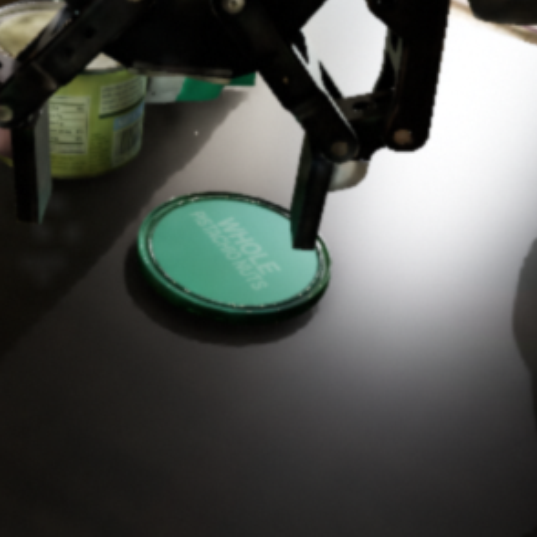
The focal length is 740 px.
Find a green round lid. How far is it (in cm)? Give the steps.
Pixel: (256, 263)
Endpoints: (137, 242), (330, 274)
Size in the image = sqrt((330 - 137)^2 + (274 - 242)^2) = 196 px
True size: about 9.0 cm
Depth = focal length * true size / size in the image = 740 * 9.0 / 196 = 34.0 cm
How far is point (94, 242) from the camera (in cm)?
34.5
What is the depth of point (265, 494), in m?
0.250
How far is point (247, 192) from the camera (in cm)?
40.1
